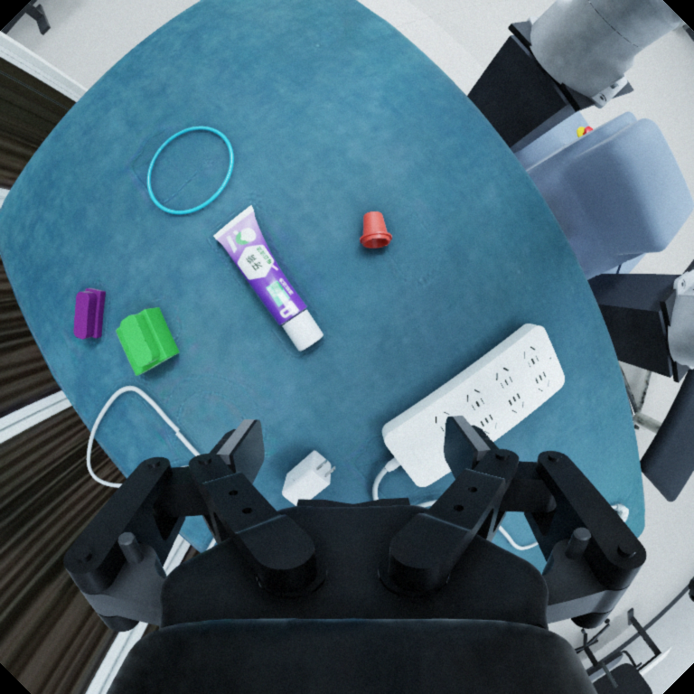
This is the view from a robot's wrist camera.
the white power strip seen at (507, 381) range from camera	34 centimeters
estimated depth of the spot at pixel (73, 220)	32 centimeters
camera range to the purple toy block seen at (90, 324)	32 centimeters
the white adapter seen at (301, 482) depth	33 centimeters
